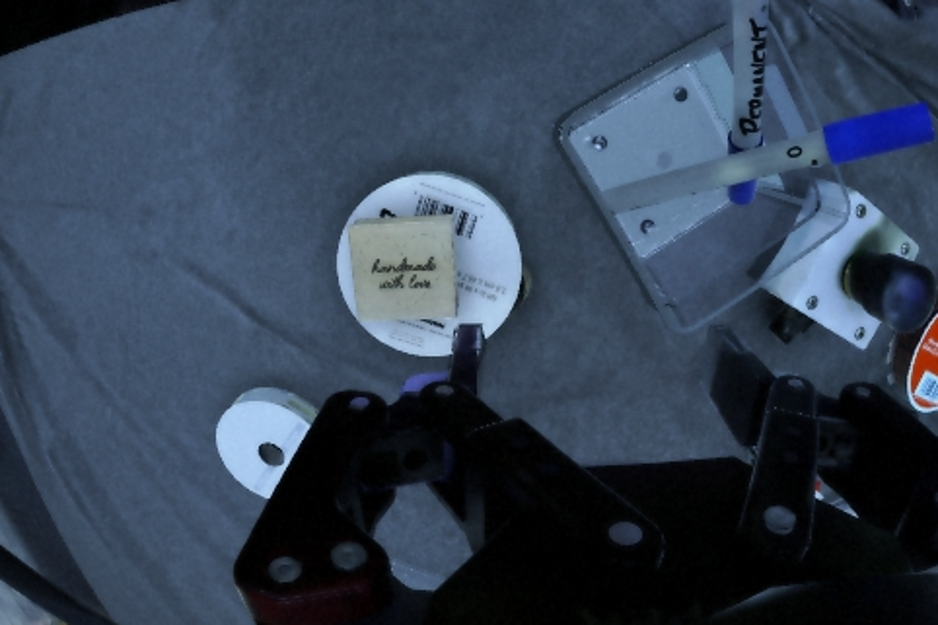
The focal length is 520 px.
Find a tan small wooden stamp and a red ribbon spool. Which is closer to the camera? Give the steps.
Tan small wooden stamp: pixel (409, 257), depth ≈ 24.8 cm
Red ribbon spool: pixel (935, 347), depth ≈ 30.9 cm
Comparison: 24.8 < 30.9
Closer: tan small wooden stamp
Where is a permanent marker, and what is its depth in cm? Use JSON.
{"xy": [748, 73], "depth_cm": 18.0}
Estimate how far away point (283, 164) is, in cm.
27.3
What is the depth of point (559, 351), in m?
0.317
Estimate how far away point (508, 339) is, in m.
0.312
